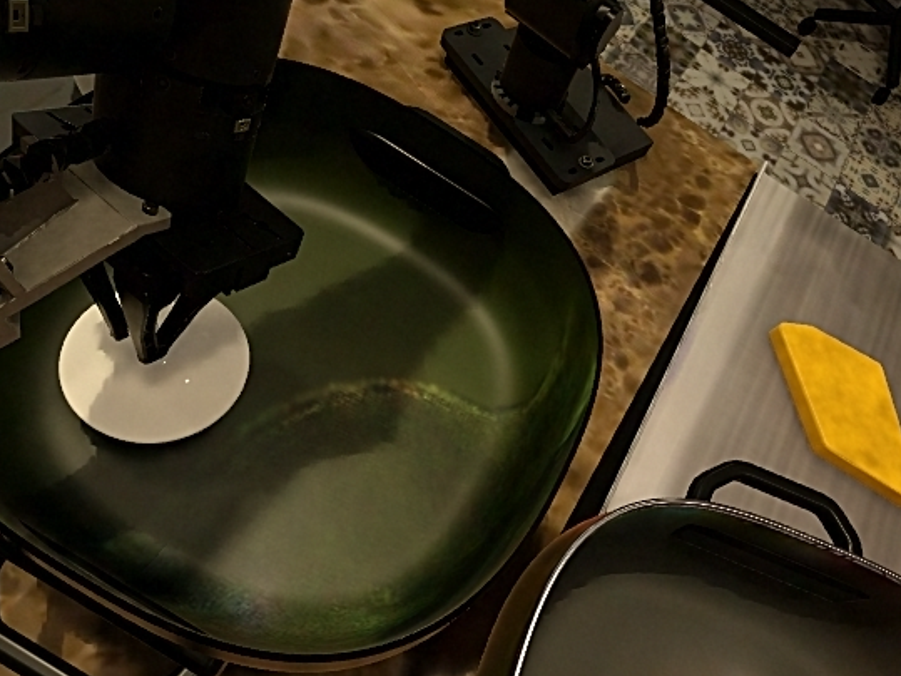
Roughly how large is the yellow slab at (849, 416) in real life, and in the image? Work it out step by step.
Real span ≈ 16.1 cm
Endpoints: (816, 328), (878, 493)
Apparent span = √((878 − 816)² + (493 − 328)²) = 176 px
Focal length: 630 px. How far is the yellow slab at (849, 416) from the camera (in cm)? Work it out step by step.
Depth = focal length × real span ÷ apparent span = 630 × 16.1 ÷ 176 = 57.6 cm
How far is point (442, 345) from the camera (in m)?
0.431
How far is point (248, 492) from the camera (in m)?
0.363
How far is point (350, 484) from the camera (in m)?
0.379
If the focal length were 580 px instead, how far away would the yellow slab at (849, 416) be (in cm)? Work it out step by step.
Depth = focal length × real span ÷ apparent span = 580 × 16.1 ÷ 176 = 53.1 cm
